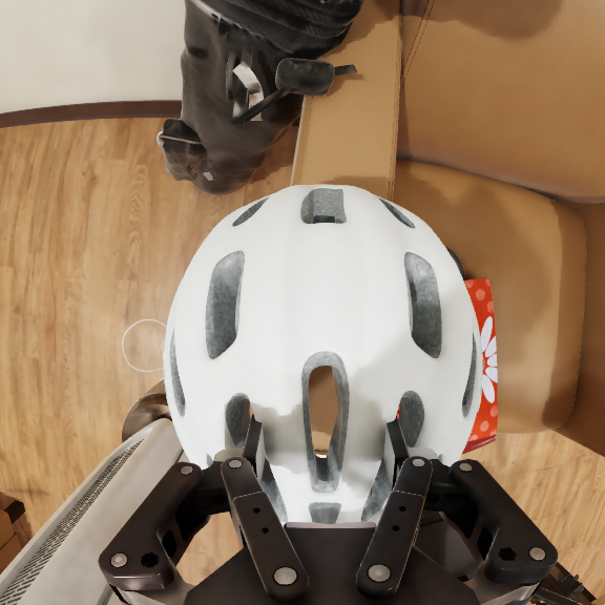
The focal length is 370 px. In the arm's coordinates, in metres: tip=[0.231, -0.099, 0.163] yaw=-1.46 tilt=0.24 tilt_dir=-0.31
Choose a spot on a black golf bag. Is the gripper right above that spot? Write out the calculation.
Black golf bag: at (248, 40)
Where the gripper would land: (304, 356)
Gap right in the image ≈ -0.062 m
Gap up in the image ≈ 0.345 m
Image right, in the arm's axes = (cos(yaw), sin(yaw)) = (cos(-1.46), sin(-1.46)) = (0.111, -0.994)
Image up, in the arm's axes = (-sin(yaw), cos(yaw)) = (0.994, 0.111)
Move = gap right · image right + gap up · image up = -0.062 · (0.111, -0.994) + 0.345 · (0.994, 0.111) = (0.336, 0.100) m
Goal = tip + move = (0.231, -0.099) + (0.336, 0.100) = (0.567, 0.001) m
Distance to move = √(0.336² + 0.100²) = 0.351 m
Lined up (within 0.02 m)? 0.351 ≥ 0.02, so no
